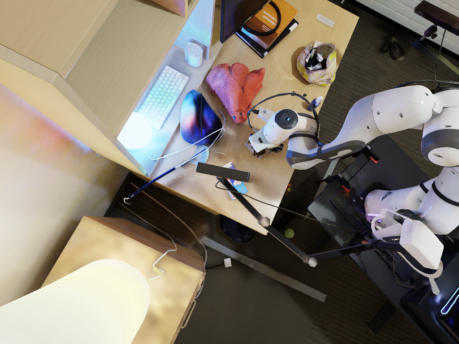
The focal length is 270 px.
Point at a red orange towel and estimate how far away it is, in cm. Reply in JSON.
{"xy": [219, 80], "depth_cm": 112.1}
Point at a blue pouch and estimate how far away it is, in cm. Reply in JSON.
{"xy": [199, 111], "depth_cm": 113.8}
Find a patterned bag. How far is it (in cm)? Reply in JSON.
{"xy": [327, 70], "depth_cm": 123.0}
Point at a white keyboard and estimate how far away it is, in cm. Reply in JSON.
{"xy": [160, 101], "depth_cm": 116.4}
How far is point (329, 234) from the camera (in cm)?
114.2
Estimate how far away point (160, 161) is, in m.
1.138
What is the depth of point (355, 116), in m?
0.717
